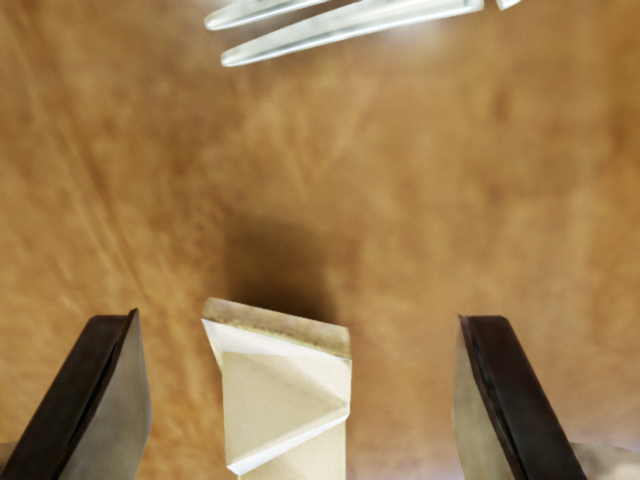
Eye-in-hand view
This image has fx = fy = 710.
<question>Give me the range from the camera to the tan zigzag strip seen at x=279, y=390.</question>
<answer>5.0 inches</answer>
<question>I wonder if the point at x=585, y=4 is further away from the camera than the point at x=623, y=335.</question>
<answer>no</answer>
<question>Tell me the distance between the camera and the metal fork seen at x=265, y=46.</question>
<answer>3.9 inches</answer>
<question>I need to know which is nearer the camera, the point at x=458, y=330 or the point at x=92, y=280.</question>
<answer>the point at x=458, y=330</answer>
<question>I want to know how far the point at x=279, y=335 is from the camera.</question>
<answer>4.5 inches</answer>
